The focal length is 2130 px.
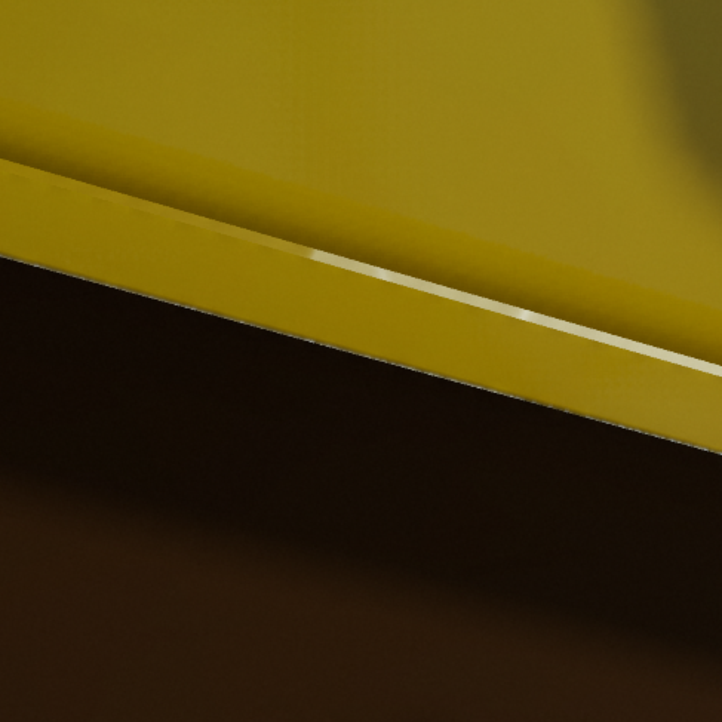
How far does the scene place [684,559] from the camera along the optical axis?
348mm

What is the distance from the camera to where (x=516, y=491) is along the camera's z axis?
13.15 inches

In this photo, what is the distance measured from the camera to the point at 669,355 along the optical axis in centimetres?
20.9

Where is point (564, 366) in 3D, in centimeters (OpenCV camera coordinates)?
(2.0, 0.1, 20.8)

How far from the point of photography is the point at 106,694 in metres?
0.354

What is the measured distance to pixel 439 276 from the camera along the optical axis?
20.8 cm

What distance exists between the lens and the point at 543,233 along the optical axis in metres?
0.207

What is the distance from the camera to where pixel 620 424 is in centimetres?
21.3

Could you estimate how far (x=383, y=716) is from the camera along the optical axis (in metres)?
0.365

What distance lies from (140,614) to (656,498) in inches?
3.33

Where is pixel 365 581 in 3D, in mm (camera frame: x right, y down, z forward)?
(1, 36, 343)

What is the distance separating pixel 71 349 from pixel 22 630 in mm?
59

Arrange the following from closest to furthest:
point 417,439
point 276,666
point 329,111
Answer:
point 329,111, point 417,439, point 276,666

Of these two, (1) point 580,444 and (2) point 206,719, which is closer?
(1) point 580,444

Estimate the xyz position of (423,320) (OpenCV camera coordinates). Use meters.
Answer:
(0.006, -0.004, 0.203)

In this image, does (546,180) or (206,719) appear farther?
(206,719)

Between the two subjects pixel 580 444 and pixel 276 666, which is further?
pixel 276 666

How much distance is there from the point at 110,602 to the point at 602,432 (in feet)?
0.272

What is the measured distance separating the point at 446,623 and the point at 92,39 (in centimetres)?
18.1

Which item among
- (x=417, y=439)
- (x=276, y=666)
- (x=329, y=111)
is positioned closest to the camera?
(x=329, y=111)

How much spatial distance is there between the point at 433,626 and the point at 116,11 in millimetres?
182

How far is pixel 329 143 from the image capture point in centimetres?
19.9

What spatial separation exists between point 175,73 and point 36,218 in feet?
0.060
